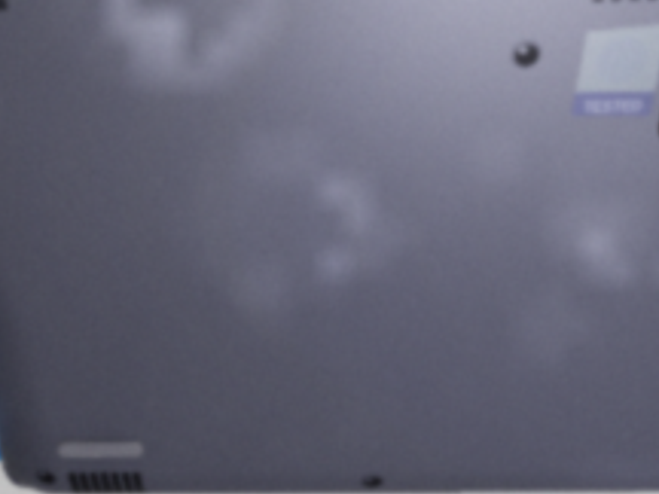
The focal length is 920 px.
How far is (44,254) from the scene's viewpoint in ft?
0.77

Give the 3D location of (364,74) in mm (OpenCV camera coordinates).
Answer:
(8, -40, 212)

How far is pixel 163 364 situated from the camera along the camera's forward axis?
259 mm

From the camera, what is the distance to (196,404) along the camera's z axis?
26.8 centimetres

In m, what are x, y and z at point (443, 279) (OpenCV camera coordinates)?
(0.029, 0.008, 0.247)

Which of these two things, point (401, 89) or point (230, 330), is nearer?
point (401, 89)

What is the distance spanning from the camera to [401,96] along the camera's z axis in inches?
8.49

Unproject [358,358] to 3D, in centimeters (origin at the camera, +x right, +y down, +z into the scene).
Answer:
(0.7, 3.0, 26.1)

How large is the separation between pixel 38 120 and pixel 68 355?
0.241 feet

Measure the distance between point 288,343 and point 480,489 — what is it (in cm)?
8.3

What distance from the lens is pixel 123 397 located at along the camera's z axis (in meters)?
0.27

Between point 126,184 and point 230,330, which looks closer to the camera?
point 126,184

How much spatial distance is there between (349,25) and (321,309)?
0.08 metres

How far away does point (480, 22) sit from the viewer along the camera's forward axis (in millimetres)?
207

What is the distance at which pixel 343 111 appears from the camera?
0.712 ft

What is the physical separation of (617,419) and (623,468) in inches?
0.79

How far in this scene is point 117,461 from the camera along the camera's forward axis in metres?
0.28

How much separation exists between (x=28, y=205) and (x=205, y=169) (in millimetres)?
47

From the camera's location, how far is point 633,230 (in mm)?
241

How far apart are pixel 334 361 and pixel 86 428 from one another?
76 millimetres
